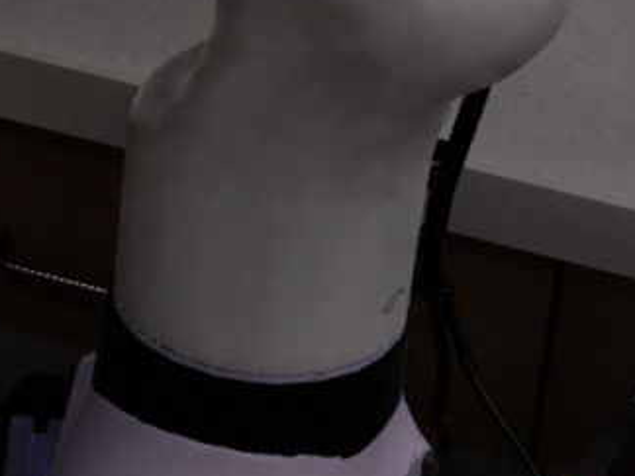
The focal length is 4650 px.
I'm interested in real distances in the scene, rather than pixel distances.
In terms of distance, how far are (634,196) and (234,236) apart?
0.47m

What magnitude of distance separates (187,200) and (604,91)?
54.1cm

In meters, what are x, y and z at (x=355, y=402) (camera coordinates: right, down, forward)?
(0.014, 0.060, 1.699)

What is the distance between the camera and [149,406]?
1700mm

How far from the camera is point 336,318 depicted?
1678 mm

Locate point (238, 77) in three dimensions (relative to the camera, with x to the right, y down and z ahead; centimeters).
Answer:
(-2.7, -5.5, 160.3)

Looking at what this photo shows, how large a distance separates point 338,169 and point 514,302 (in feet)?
1.78

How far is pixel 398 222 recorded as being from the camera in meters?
1.67

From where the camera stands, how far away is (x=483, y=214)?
2.10m

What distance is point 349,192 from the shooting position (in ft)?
5.38

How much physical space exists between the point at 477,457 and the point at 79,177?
314 millimetres

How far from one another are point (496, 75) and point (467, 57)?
2.2 cm

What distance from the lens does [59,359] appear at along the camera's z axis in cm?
200.4

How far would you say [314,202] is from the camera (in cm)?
164.1

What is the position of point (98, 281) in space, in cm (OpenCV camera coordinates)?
(-10.5, 2.1, 222.7)

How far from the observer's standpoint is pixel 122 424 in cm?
170.8

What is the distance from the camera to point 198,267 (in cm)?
166.6

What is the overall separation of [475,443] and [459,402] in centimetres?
2.3
